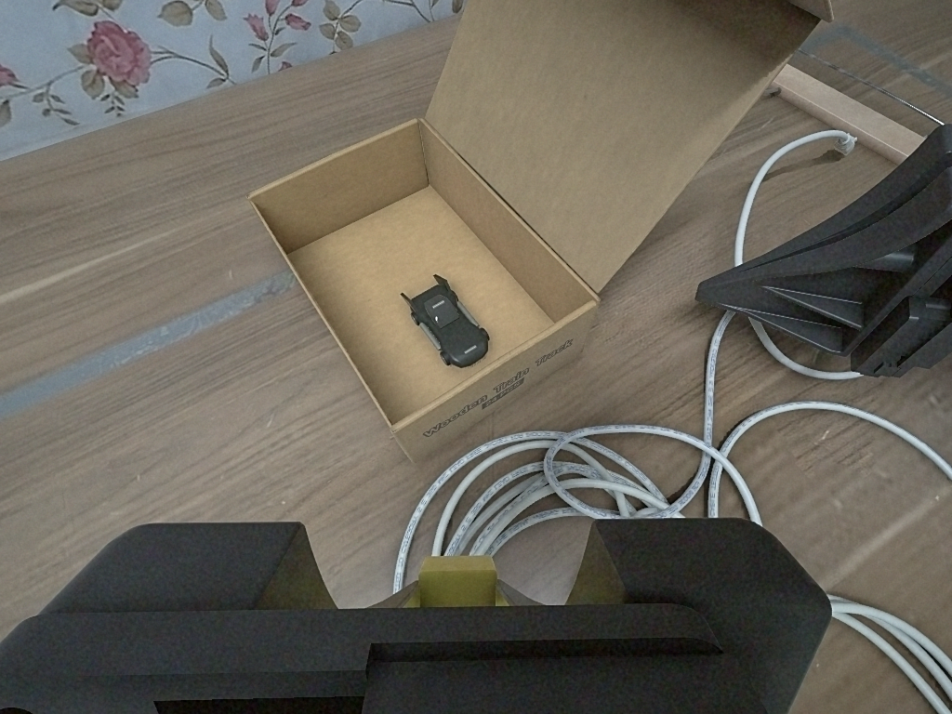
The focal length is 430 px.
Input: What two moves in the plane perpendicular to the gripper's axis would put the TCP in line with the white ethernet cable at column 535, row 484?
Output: 44 millimetres right / 34 millimetres down
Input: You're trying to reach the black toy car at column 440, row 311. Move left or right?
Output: left
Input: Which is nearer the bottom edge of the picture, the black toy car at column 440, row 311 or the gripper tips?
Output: the gripper tips
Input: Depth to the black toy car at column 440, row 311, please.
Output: ~297 millimetres
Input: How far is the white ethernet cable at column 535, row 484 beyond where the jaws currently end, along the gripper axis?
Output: ~98 millimetres
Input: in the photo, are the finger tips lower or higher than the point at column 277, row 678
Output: higher
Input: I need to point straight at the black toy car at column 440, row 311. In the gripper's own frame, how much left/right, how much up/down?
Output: 12 millimetres left / 46 millimetres up
